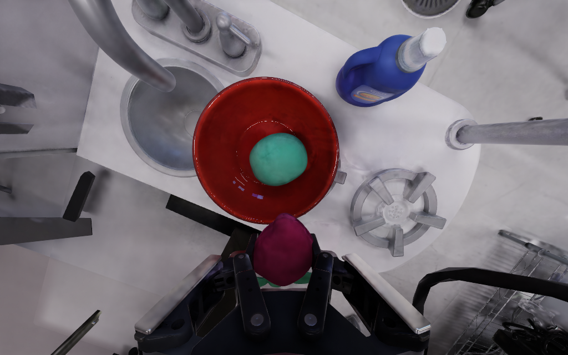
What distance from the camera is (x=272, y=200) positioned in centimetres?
23.9

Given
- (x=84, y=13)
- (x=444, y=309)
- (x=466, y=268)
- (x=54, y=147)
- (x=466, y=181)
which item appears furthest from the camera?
(x=444, y=309)

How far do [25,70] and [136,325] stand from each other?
0.948 ft

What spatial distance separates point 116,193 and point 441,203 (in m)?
1.033

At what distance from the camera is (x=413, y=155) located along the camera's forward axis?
272 mm

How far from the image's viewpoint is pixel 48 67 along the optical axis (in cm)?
20.3

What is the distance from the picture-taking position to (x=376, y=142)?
0.879ft

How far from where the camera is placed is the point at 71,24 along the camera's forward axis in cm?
20.6

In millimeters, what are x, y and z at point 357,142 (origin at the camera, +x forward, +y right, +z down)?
(268, 109, -52)

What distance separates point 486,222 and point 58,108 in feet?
4.291

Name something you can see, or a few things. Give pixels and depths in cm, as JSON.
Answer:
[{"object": "blue bottle", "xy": [363, 79], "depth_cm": 18.6}, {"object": "green ball", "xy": [276, 154], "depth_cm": 18.7}, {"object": "toy tap knob", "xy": [229, 33], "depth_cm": 18.7}, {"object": "toy tap spout", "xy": [101, 21], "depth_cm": 10.2}, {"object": "magenta toy", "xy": [292, 262], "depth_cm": 14.8}]

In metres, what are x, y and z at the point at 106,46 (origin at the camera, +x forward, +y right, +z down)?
(0.111, -0.109, -0.080)

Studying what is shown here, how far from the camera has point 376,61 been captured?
161 mm

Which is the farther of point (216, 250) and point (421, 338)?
point (216, 250)

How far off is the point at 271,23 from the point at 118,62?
0.630 ft

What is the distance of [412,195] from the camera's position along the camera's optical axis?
0.260m

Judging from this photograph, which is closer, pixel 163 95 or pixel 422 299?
pixel 422 299

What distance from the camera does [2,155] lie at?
0.661ft
